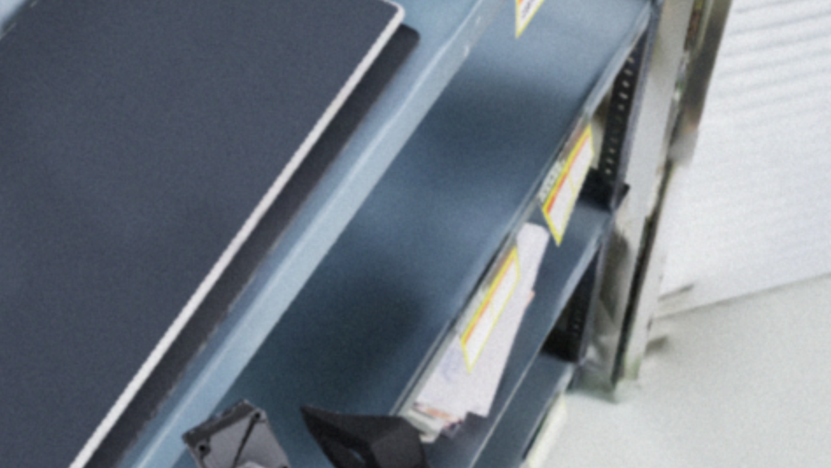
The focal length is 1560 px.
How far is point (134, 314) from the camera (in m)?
0.78
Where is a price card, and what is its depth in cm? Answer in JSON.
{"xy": [563, 177], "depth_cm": 136.7}
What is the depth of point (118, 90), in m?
0.86
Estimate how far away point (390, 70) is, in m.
0.89
